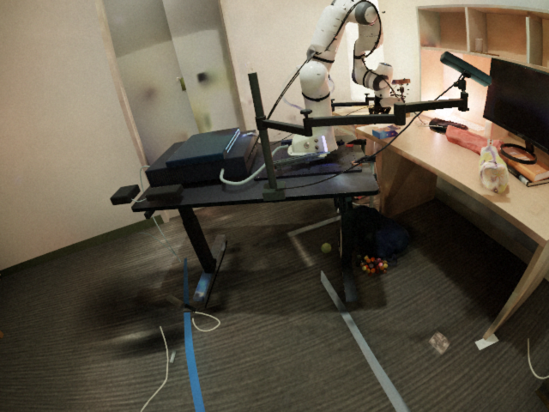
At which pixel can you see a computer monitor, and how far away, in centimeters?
(529,88), 71.6 centimeters

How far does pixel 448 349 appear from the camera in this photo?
1.018 meters

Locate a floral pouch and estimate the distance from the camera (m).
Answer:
[496, 181], 0.776 m

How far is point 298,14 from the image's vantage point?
1.856 metres

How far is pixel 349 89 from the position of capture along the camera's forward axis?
2327mm

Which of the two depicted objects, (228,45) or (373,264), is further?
(228,45)

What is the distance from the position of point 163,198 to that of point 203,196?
0.565 feet

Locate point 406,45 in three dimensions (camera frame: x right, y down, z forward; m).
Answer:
(1.064, -1.293, 1.756)

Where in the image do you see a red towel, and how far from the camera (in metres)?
(456, 137), 1.158 metres

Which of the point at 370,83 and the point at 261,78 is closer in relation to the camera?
the point at 370,83

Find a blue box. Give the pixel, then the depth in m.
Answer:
[384,134], 1.349 m

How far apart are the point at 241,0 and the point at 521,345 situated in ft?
9.532

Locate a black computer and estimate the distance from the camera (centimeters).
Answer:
(213,149), 111.1 centimeters

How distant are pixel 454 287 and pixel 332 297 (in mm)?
744

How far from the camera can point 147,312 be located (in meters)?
1.543

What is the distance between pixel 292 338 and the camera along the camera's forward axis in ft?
4.212

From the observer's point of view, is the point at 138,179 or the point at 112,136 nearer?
the point at 112,136

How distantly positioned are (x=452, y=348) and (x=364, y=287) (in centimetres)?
62.1

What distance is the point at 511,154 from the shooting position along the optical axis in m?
0.897

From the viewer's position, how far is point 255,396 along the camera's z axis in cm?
103.6

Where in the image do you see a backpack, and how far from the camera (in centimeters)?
(364, 221), 168.4 centimeters

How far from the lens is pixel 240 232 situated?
2120 millimetres

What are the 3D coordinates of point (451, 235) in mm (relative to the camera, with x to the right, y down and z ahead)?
(1269, 212, 1658)
